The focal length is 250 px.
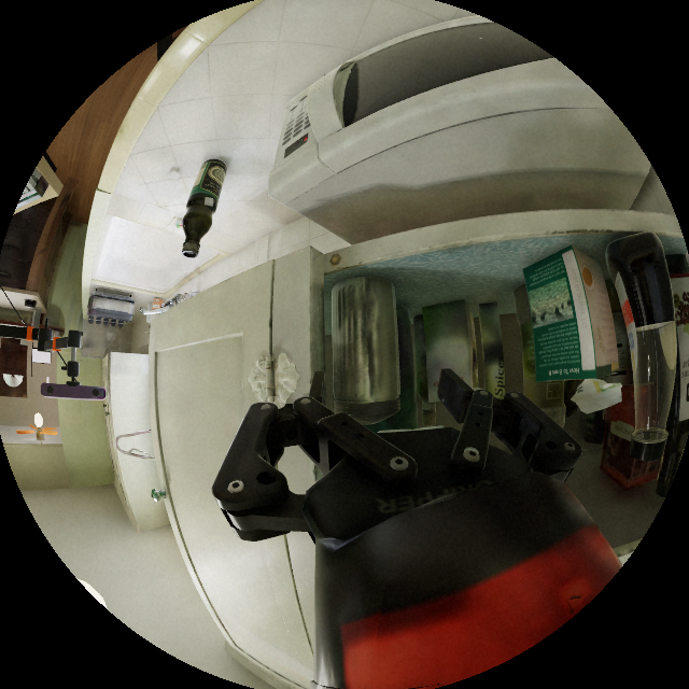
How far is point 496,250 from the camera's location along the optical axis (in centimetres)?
16.5

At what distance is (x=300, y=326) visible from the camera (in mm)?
204

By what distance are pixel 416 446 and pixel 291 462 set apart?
15.2 centimetres

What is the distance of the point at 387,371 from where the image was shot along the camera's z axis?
223 millimetres

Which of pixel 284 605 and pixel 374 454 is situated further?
pixel 284 605

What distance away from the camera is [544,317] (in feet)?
0.560

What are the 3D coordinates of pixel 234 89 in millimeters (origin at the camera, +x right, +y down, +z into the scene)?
(-185, -426, 218)

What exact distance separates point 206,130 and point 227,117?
0.181 ft

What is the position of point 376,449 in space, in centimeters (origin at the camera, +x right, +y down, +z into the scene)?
(1.0, 3.4, 7.4)

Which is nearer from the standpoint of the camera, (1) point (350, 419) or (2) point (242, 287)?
(1) point (350, 419)

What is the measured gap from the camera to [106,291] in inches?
36.10

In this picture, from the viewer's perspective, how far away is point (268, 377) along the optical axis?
0.210m

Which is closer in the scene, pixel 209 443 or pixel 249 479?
pixel 249 479

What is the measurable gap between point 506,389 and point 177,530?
752mm

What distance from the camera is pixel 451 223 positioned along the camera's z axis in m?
0.166

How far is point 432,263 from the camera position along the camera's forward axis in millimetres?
200

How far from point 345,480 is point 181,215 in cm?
79.8
